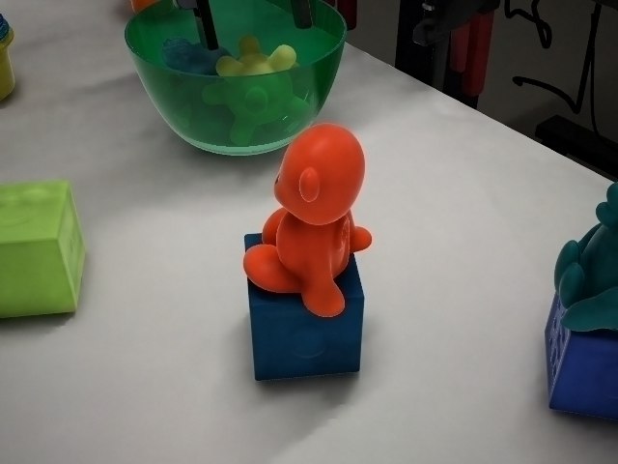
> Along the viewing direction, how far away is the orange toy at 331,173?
That's 12.1 inches.
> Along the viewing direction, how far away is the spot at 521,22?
That's 87.1 inches.
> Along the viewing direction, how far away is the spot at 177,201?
That's 19.5 inches.
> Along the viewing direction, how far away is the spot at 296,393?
That's 14.6 inches.
